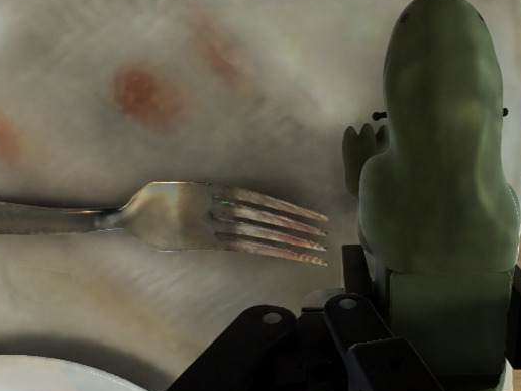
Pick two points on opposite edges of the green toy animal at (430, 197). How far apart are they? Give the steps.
Actual span ~ 4.0 cm
Endpoints: (357, 207), (512, 187)
Span in pixels = sqrt((512 - 357)**2 + (207 - 187)**2) = 156 px
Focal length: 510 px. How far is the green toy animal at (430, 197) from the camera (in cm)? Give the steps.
Distance from the camera = focal length * actual span / span in pixels = 510 * 4.0 / 156 = 13.1 cm
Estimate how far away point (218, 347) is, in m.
0.106
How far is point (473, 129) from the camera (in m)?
0.119
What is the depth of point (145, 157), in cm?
18.1
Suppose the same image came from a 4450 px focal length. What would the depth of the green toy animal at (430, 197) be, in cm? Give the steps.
Distance from the camera = focal length * actual span / span in pixels = 4450 * 4.0 / 156 = 114.1 cm
